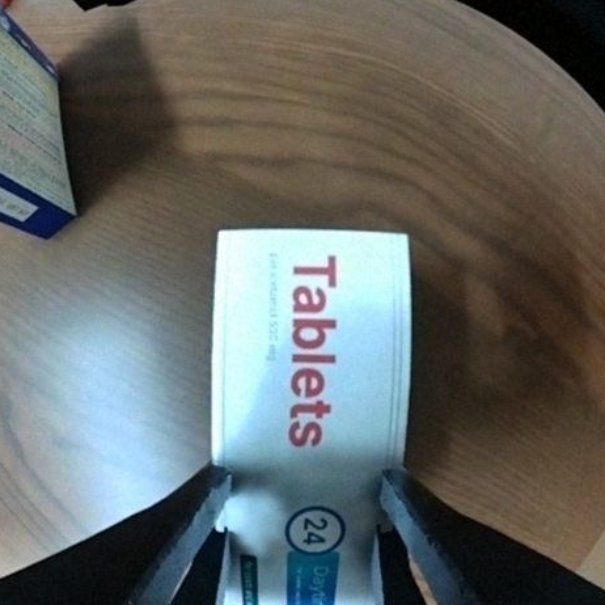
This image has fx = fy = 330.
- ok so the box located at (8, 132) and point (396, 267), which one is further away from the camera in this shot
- The box located at (8, 132) is more distant.
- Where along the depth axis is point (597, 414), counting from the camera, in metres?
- Around 0.142 metres.
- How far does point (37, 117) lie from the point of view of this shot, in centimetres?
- Depth: 13.5 centimetres.
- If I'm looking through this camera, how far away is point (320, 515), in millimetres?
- Its depth is about 72 millimetres.
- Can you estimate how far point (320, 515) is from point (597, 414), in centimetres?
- Roughly 19.5 centimetres.
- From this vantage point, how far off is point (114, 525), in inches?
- Somewhere near 1.6 inches.
